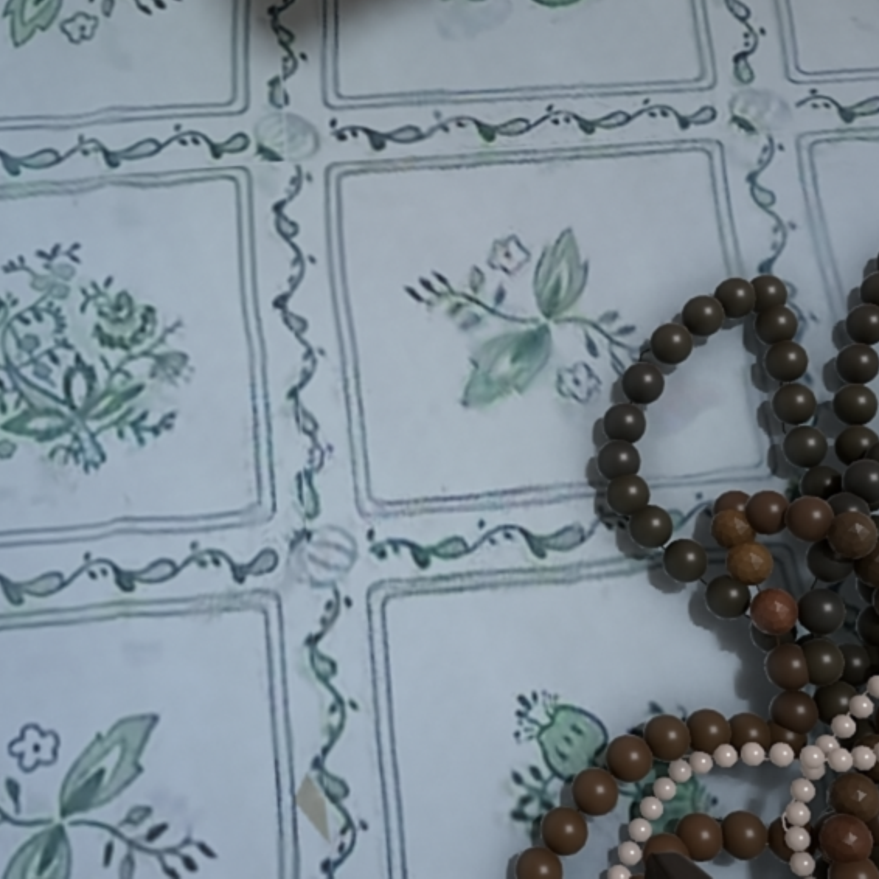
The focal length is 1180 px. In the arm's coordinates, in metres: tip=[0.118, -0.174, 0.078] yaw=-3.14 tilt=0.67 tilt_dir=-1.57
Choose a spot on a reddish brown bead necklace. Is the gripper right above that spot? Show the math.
Reddish brown bead necklace: at (761, 516)
Where the gripper would land: (338, 847)
Gap right in the image ≈ 0.077 m
Gap up in the image ≈ 0.058 m
Image right, in the arm's axes = (cos(yaw), sin(yaw)) = (cos(-3.14), sin(-3.14)) = (-1.000, -0.002)
Image up, in the arm's axes = (-sin(yaw), cos(yaw)) = (0.002, -1.000)
Move = gap right * image right + gap up * image up = 0.077 * (-1.000, -0.002) + 0.058 * (0.002, -1.000) = (-0.077, -0.058) m
Goal = tip + move = (0.118, -0.174) + (-0.077, -0.058) = (0.041, -0.232) m
Length of the move = sqrt((-0.077)^2 + (-0.058)^2) = 0.096 m
Lined up (within 0.02 m)? 0.096 >= 0.02, so no
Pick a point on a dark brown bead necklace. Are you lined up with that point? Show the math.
Dark brown bead necklace: at (851, 443)
Where the gripper would land: (338, 847)
Gap right in the image ≈ 0.097 m
Gap up in the image ≈ 0.073 m
Image right, in the arm's axes = (cos(yaw), sin(yaw)) = (cos(-3.14), sin(-3.14)) = (-1.000, -0.002)
Image up, in the arm's axes = (-sin(yaw), cos(yaw)) = (0.002, -1.000)
Move = gap right * image right + gap up * image up = 0.097 * (-1.000, -0.002) + 0.073 * (0.002, -1.000) = (-0.097, -0.073) m
Goal = tip + move = (0.118, -0.174) + (-0.097, -0.073) = (0.021, -0.247) m
Length of the move = sqrt((-0.097)^2 + (-0.073)^2) = 0.121 m
Lined up (within 0.02 m)? 0.121 >= 0.02, so no
